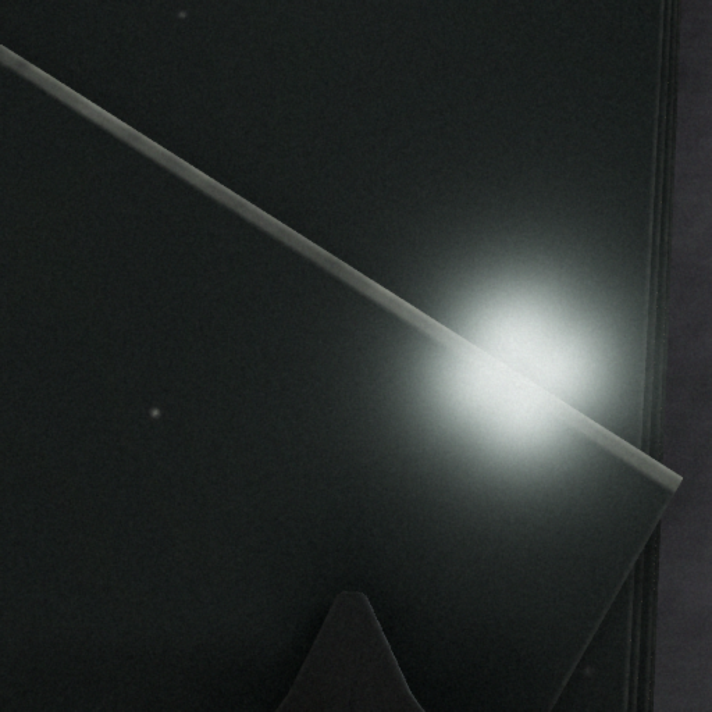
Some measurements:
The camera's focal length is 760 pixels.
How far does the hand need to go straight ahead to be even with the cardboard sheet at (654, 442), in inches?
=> around 1.3 inches
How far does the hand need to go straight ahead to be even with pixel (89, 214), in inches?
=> around 2.3 inches
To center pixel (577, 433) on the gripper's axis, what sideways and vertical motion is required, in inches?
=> 1.7 inches right; 0.7 inches up
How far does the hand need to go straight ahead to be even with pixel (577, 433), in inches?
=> around 1.2 inches
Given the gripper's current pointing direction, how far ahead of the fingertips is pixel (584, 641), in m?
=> around 0.006 meters
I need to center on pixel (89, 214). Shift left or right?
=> left
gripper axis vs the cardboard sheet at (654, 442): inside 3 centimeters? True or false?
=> false
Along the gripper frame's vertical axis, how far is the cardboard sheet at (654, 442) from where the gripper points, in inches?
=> 0.6 inches up
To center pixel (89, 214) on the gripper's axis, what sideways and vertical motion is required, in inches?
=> 2.1 inches left; 2.1 inches up
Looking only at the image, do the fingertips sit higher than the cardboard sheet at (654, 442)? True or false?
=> false
